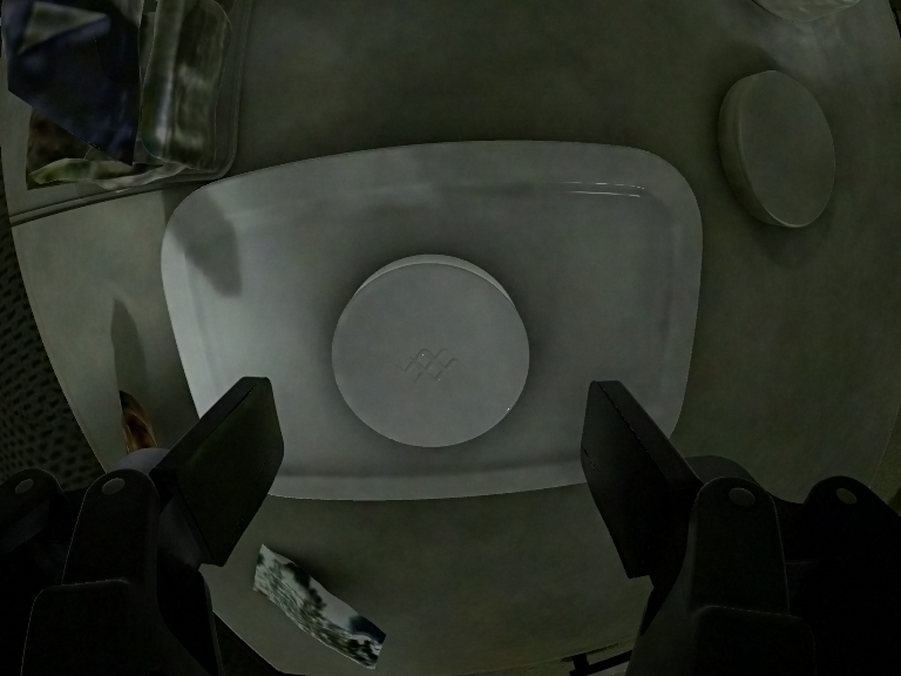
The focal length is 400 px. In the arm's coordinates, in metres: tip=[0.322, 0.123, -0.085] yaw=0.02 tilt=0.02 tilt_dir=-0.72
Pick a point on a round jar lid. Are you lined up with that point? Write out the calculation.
Round jar lid: pixel (767, 123)
Going straight down, the gripper lands at: (431, 395)
Gap right in the picture ≈ 0.123 m
Gap up in the picture ≈ 0.088 m
Picture right, in the arm's axes = (cos(yaw), sin(yaw)) = (cos(0.02), sin(0.02)) = (1.000, 0.020)
Picture up, in the arm's axes = (-sin(yaw), cos(yaw)) = (-0.020, 1.000)
Move = gap right * picture right + gap up * picture up = 0.123 * (1.000, 0.020) + 0.088 * (-0.020, 1.000) = (0.121, 0.090) m
Target = tip + move = (0.322, 0.123) + (0.121, 0.090) = (0.443, 0.213) m
Distance to move = sqrt(0.121^2 + 0.090^2) = 0.151 m
Lined up (within 0.02 m)? 0.151 >= 0.02, so no
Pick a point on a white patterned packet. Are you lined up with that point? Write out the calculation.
White patterned packet: pixel (329, 624)
Going straight down, the gripper lands at: (431, 395)
Gap right in the picture ≈ -0.058 m
Gap up in the picture ≈ -0.148 m
Picture right, in the arm's axes = (cos(yaw), sin(yaw)) = (cos(0.02), sin(0.02)) = (1.000, 0.020)
Picture up, in the arm's axes = (-sin(yaw), cos(yaw)) = (-0.020, 1.000)
Move = gap right * picture right + gap up * picture up = -0.058 * (1.000, 0.020) + (-0.148) * (-0.020, 1.000) = (-0.055, -0.149) m
Target = tip + move = (0.322, 0.123) + (-0.055, -0.149) = (0.267, -0.026) m
Distance to move = sqrt((-0.055)^2 + (-0.149)^2) = 0.159 m
Lined up (within 0.02 m)? 0.159 >= 0.02, so no
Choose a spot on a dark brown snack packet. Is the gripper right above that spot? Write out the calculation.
Dark brown snack packet: pixel (135, 418)
Going straight down, the gripper lands at: (431, 395)
Gap right in the picture ≈ -0.113 m
Gap up in the picture ≈ -0.021 m
Picture right, in the arm's axes = (cos(yaw), sin(yaw)) = (cos(0.02), sin(0.02)) = (1.000, 0.020)
Picture up, in the arm's axes = (-sin(yaw), cos(yaw)) = (-0.020, 1.000)
Move = gap right * picture right + gap up * picture up = -0.113 * (1.000, 0.020) + (-0.021) * (-0.020, 1.000) = (-0.113, -0.023) m
Target = tip + move = (0.322, 0.123) + (-0.113, -0.023) = (0.209, 0.100) m
Distance to move = sqrt((-0.113)^2 + (-0.023)^2) = 0.115 m
Lined up (within 0.02 m)? 0.115 >= 0.02, so no
